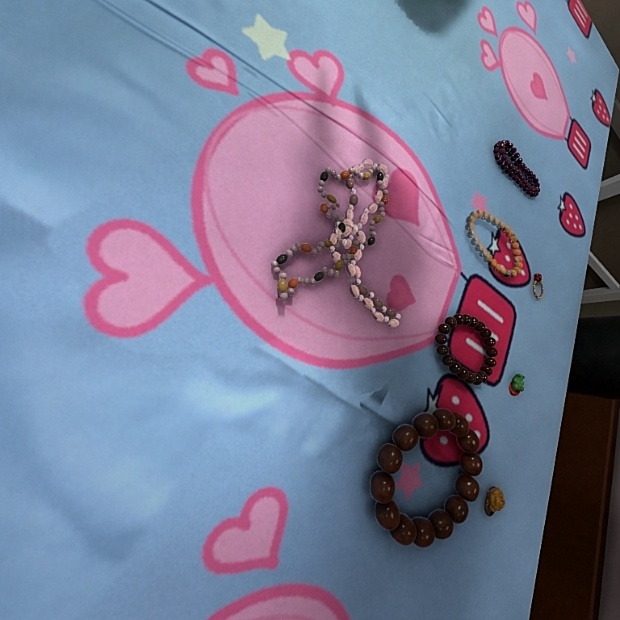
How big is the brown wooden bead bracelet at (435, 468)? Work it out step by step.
Actual size ≈ 10.0 cm
Opposite edges: (380, 525), (473, 431)
Apparent size = √((473 - 380)² + (525 - 431)²) = 132 px
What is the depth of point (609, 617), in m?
0.86
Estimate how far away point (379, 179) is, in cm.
20.6
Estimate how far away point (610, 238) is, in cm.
89.4
